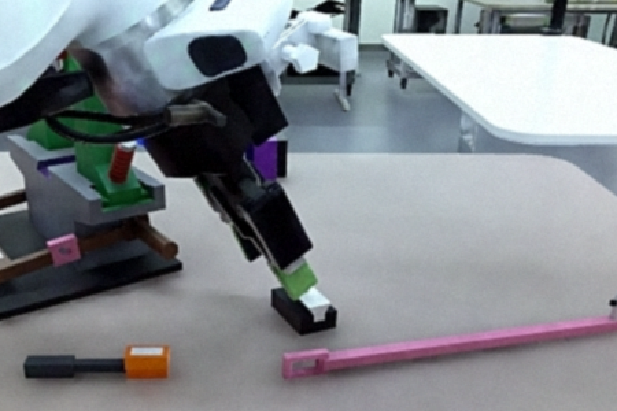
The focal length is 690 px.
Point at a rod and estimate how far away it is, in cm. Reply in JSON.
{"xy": [501, 337], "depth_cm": 51.1}
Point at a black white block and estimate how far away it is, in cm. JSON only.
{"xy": [317, 307], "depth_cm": 52.8}
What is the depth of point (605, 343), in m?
0.523
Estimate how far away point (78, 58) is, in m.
0.399
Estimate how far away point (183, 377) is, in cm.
48.6
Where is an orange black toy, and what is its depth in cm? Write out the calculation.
Location: (158, 355)
Opposite edges: (25, 362), (168, 362)
Span in pixels = 168 − 25 = 143 px
Physical span ≈ 10.1 cm
Depth = focal length × physical span ÷ span in pixels = 690 × 10.1 ÷ 143 = 48.7 cm
